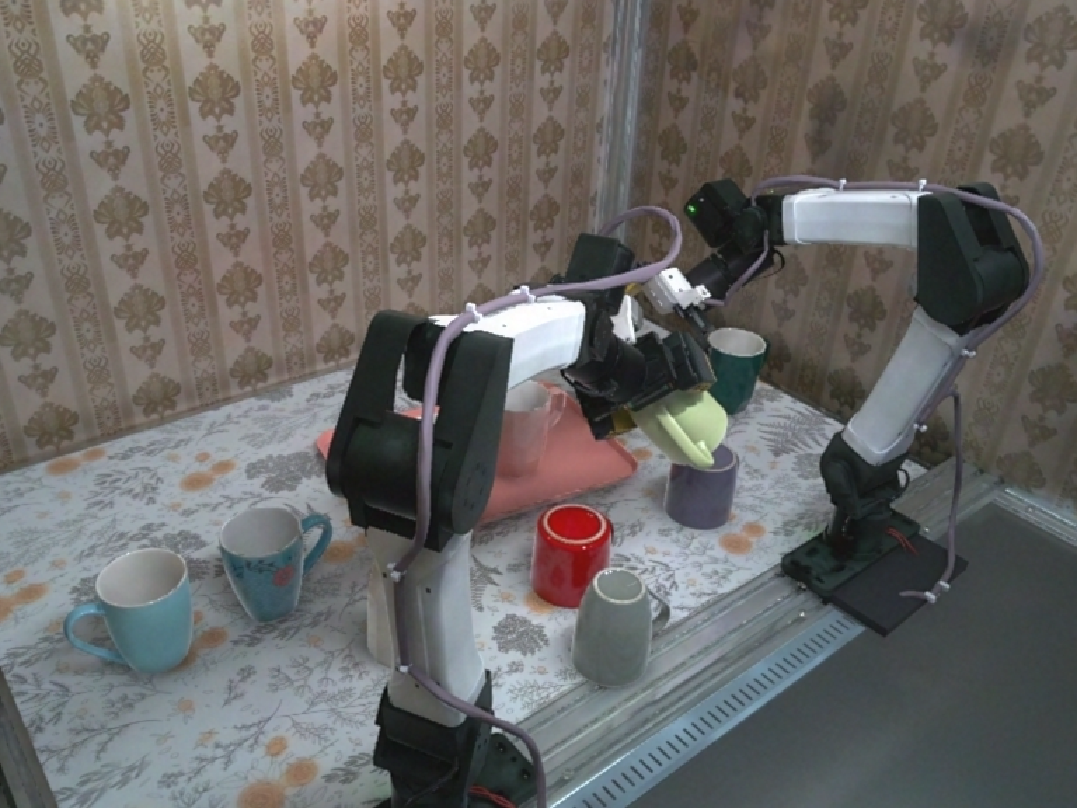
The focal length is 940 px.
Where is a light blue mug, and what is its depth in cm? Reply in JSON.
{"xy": [145, 582], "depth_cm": 94.9}
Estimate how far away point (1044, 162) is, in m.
1.131
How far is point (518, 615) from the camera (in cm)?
102.7
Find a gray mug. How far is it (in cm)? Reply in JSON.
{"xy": [613, 619], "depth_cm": 90.9}
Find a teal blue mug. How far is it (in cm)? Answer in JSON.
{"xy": [258, 547], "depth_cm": 101.8}
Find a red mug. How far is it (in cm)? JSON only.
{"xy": [570, 543], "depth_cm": 100.3}
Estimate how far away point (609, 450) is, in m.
1.303
